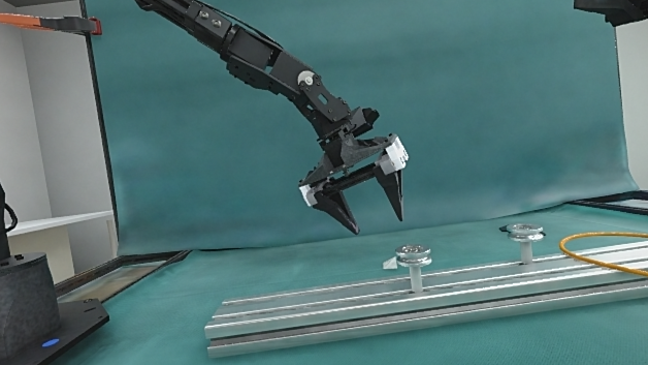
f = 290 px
1. Distance from the silver aluminium rail at (410, 303) to the spot at (147, 113)? Use centimetres.
About 68.0 centimetres.
2. Distance from the spot at (325, 95) to the spot at (249, 60)? Use centimetres.
About 10.0 centimetres.
3. Distance from the spot at (359, 307) to the spot at (92, 357)? Use centimetres.
About 27.3 centimetres.
4. Distance from the spot at (459, 61) to the spot at (248, 70)? Use centimetres.
About 53.1 centimetres.
5. How far from the camera would you say the silver aluminium rail at (410, 303) is? Use centimetres.
About 26.4 centimetres.
6. When you look at this picture and think about how far things are from the camera, which would you say is nearer, the spot at (147, 113) or the spot at (92, 357)?
The spot at (92, 357).
